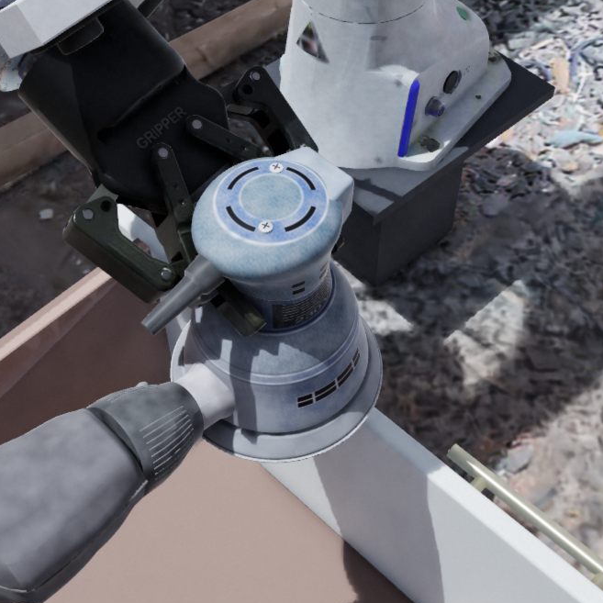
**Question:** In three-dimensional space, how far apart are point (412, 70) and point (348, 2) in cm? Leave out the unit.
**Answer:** 8.7

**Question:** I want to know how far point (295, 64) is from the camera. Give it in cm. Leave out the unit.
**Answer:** 82.6

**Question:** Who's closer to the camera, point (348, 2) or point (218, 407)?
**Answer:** point (218, 407)

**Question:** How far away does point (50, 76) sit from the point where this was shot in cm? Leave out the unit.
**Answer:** 48.5

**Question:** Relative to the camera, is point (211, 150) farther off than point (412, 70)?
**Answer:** No

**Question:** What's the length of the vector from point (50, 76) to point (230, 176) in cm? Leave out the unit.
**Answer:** 9.9

